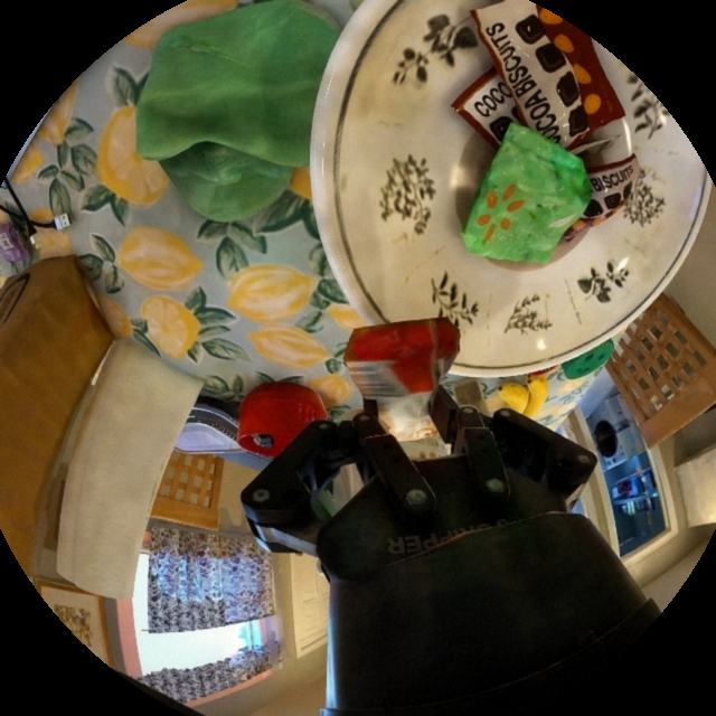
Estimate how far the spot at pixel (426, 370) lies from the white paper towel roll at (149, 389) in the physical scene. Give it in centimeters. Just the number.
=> 27.7
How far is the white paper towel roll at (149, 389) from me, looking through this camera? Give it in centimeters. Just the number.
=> 23.1
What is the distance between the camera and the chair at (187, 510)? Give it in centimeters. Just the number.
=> 73.1
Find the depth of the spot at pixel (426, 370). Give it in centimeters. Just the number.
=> 12.4
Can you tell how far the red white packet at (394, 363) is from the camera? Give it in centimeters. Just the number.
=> 12.3
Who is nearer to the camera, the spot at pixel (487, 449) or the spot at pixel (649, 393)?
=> spot at pixel (487, 449)
